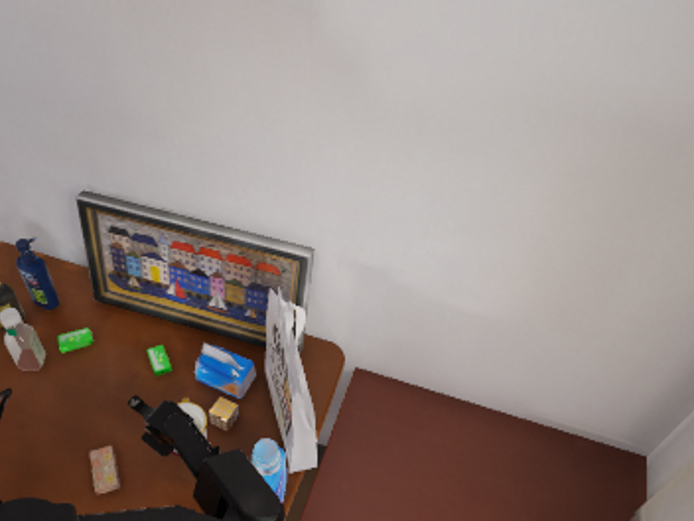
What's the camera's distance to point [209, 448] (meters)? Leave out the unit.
1.15

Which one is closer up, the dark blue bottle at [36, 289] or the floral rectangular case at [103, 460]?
floral rectangular case

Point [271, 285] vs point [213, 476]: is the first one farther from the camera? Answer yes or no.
yes

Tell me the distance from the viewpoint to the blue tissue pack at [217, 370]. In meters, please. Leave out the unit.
1.58

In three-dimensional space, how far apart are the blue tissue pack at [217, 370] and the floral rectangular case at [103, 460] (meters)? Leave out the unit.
0.34

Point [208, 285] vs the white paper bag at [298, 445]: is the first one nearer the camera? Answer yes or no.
no

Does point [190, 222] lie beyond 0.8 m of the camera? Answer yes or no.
yes

